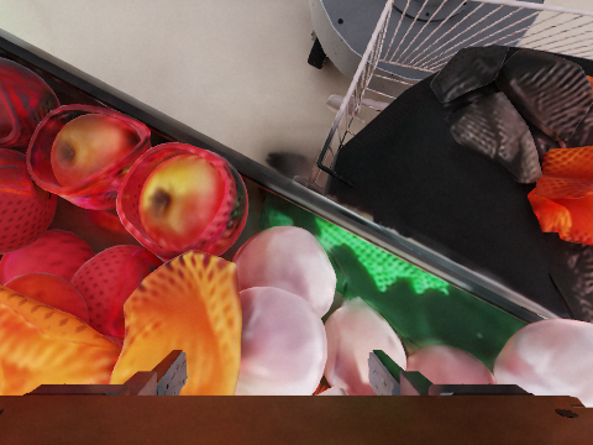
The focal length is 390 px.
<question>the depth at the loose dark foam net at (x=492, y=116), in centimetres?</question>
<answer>Around 51.0 cm.</answer>
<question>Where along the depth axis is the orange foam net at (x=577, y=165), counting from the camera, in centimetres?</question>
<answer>Close to 51.6 cm.</answer>
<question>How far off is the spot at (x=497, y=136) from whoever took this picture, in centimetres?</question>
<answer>Maybe 51.3 cm.</answer>
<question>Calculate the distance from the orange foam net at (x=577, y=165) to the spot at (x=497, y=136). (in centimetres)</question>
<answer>The distance is about 10.8 cm.</answer>
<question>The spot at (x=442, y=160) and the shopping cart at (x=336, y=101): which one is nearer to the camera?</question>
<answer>The nearer one is the spot at (x=442, y=160).</answer>
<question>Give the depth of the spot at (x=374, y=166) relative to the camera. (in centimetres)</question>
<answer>Depth: 58.5 cm.</answer>
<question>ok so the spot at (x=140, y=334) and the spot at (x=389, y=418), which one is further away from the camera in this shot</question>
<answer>The farther one is the spot at (x=140, y=334).</answer>
